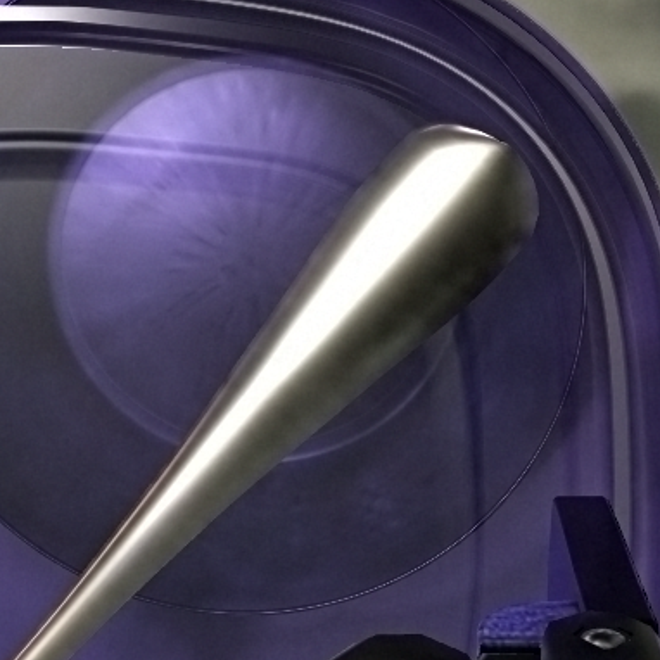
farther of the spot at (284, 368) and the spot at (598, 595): spot at (284, 368)
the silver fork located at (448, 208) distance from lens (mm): 150
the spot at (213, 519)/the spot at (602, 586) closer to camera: spot at (602, 586)
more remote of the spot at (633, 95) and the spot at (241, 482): spot at (633, 95)
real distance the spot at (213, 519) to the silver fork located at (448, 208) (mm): 53
